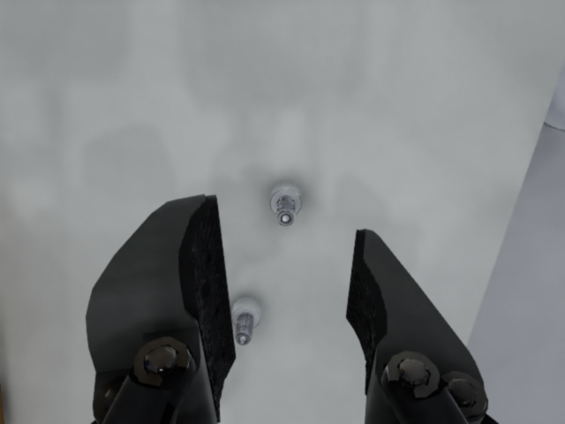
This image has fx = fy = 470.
the small metal fastener at (291, 195) camera distance (inches) = 7.2
lens-to-spot at (252, 227) distance (inches) = 7.8
depth of the spot at (538, 24) (inches) = 6.5
